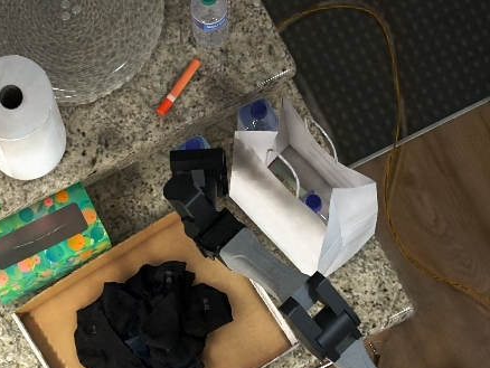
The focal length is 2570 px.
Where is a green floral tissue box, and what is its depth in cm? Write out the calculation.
Pixel: (54, 247)
Edge pixels: (24, 208), (59, 278)
Apparent size = √((59 − 24)² + (278 − 208)²) = 78 px
True size ≈ 14.7 cm
Depth = focal length × true size / apparent size = 2570 × 14.7 / 78 = 484.3 cm
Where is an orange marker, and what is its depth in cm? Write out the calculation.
Pixel: (192, 65)
Edge pixels: (169, 99), (197, 60)
Apparent size = √((197 − 169)² + (99 − 60)²) = 48 px
True size ≈ 8.8 cm
Depth = focal length × true size / apparent size = 2570 × 8.8 / 48 = 471.2 cm
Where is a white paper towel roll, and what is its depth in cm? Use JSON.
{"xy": [24, 98], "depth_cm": 431.4}
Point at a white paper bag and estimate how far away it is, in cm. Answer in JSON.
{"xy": [359, 207], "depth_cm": 442.3}
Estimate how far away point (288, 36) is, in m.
5.631
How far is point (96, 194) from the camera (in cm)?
468.2
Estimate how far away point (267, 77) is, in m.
4.595
